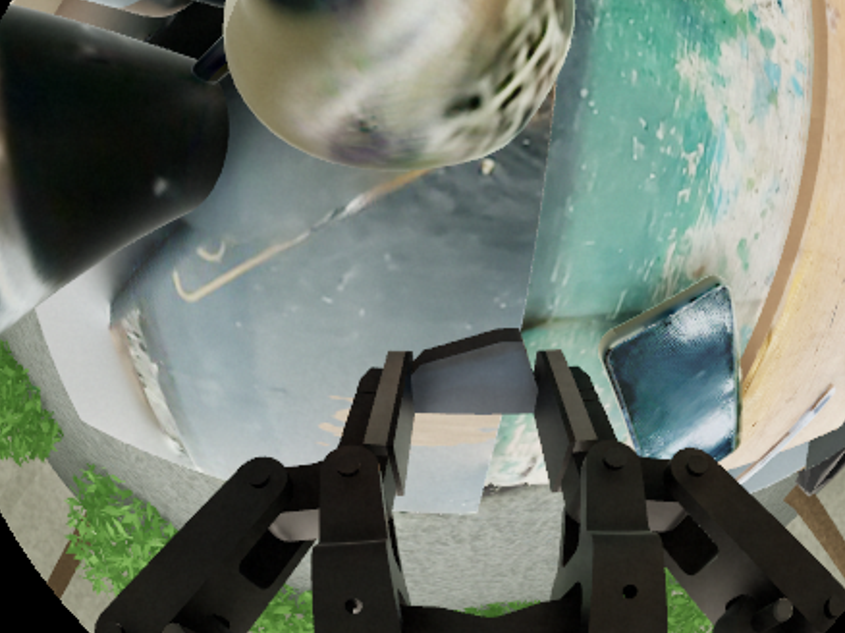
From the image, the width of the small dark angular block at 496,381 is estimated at 3.4 centimeters.
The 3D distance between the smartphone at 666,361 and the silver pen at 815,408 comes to 23.8 centimeters.
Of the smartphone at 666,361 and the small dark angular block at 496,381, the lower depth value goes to the small dark angular block.
